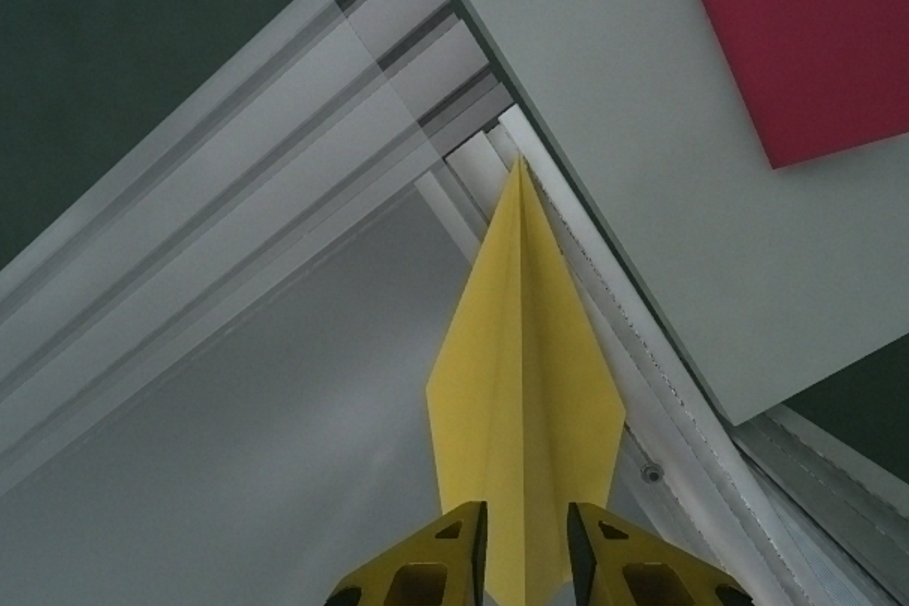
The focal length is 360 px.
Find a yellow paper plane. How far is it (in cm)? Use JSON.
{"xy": [521, 356], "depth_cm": 14.8}
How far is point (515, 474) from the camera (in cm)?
14.9
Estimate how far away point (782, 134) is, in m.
0.15
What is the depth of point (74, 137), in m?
0.92
